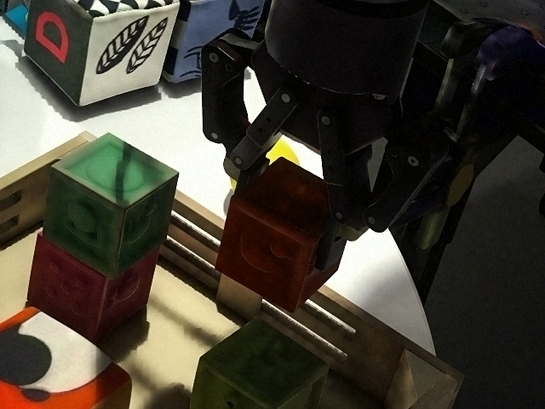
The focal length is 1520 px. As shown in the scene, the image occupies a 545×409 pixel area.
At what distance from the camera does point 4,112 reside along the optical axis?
108.7cm

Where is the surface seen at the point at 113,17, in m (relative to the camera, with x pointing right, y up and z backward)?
(-0.112, 0.132, -1.069)

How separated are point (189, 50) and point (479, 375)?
41.99 inches

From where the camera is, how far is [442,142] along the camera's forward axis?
0.77 m

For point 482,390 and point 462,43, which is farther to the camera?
point 482,390

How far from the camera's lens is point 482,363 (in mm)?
2109

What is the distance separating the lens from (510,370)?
83.07 inches

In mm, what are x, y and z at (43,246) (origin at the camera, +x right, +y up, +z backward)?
(-137, -25, -904)

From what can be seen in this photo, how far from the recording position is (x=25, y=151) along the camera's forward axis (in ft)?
3.47

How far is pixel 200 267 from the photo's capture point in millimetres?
978

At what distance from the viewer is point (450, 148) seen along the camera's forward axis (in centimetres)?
120.2

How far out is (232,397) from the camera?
33.30 inches

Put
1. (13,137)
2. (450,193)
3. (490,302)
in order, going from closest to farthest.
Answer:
(13,137)
(450,193)
(490,302)

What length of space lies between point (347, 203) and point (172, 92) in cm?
38.3

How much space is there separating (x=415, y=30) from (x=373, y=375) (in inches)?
10.35

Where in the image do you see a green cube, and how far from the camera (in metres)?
(89, 197), 0.865 metres

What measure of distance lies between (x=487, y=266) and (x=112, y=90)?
49.74 inches

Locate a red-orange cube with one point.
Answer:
[274, 233]

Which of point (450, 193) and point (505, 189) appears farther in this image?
point (505, 189)
